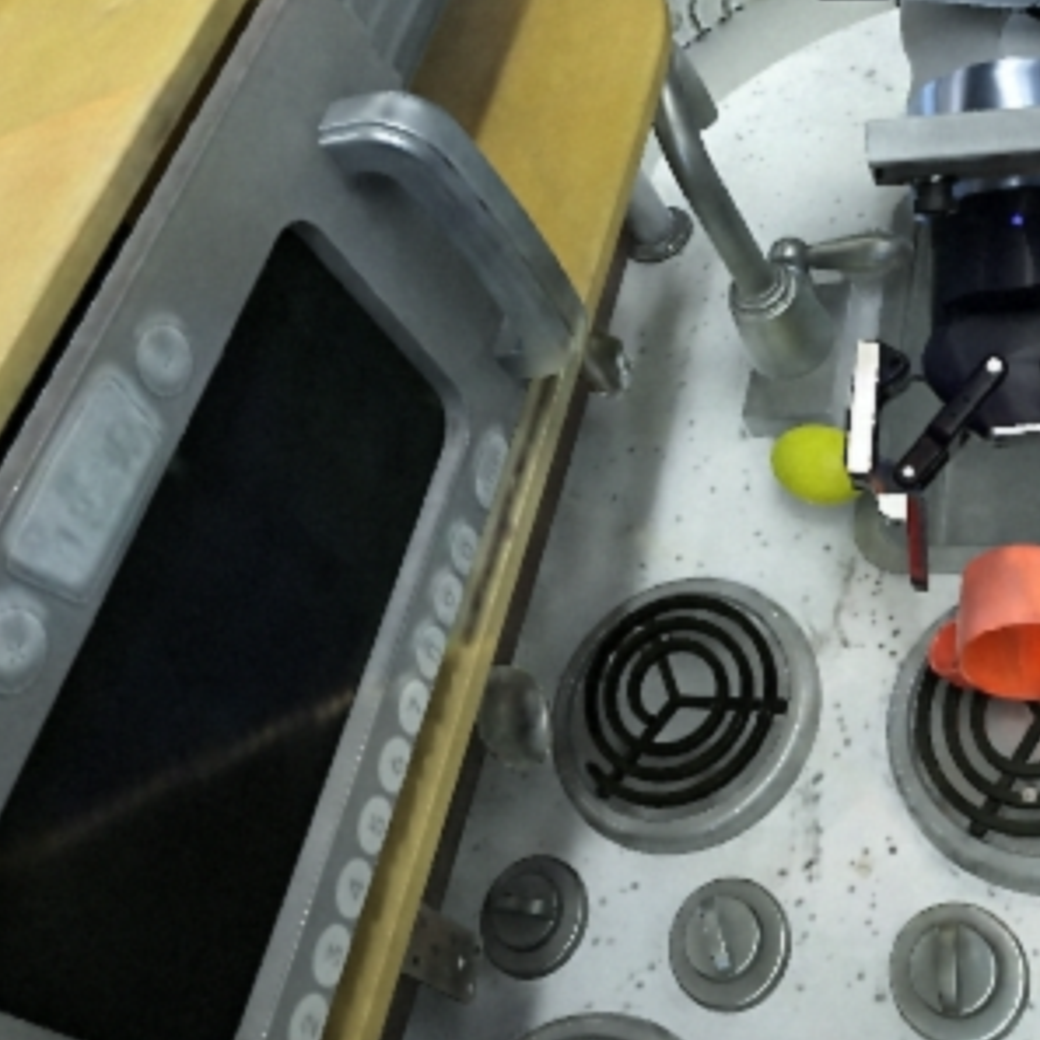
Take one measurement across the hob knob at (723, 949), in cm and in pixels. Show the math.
Physical size: about 3.4 cm
Endpoints: (723, 896), (723, 983)
Apparent size = 983 - 896 = 87 px
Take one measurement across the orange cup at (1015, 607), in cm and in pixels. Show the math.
Physical size: about 6.5 cm
Endpoints: (1015, 546), (1015, 699)
Apparent size = 699 - 546 = 153 px
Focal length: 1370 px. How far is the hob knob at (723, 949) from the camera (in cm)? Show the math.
Distance from the camera = focal length * physical size / apparent size = 1370 * 3.4 / 87 = 53.5 cm
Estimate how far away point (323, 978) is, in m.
0.339
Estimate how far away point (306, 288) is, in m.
0.367
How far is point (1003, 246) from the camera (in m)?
0.567
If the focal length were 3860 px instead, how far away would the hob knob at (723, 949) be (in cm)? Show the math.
Distance from the camera = focal length * physical size / apparent size = 3860 * 3.4 / 87 = 150.9 cm
